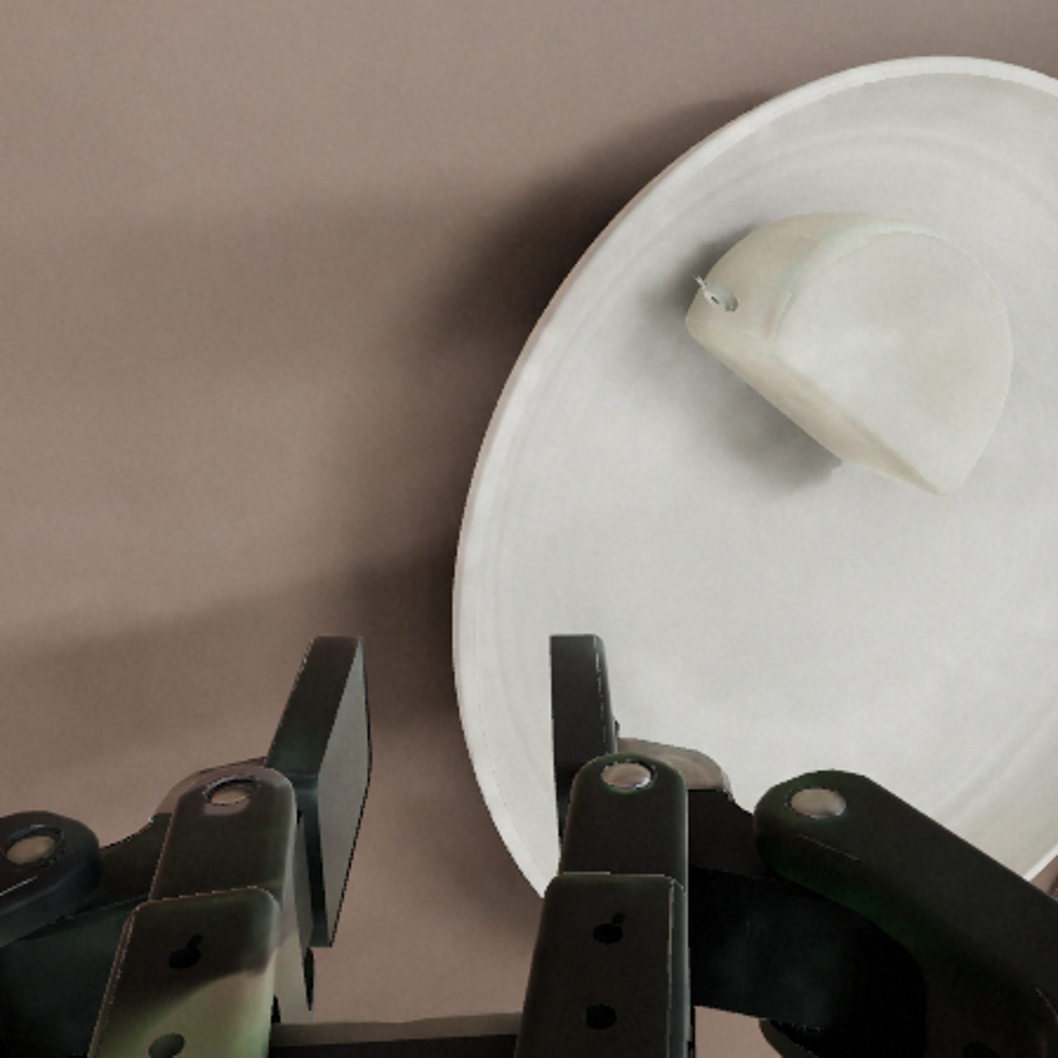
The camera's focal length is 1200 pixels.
Operator: Do you know how wide the white half-round block located at (896, 387) is? A rough figure will do.
Robot: Just about 0.06m.
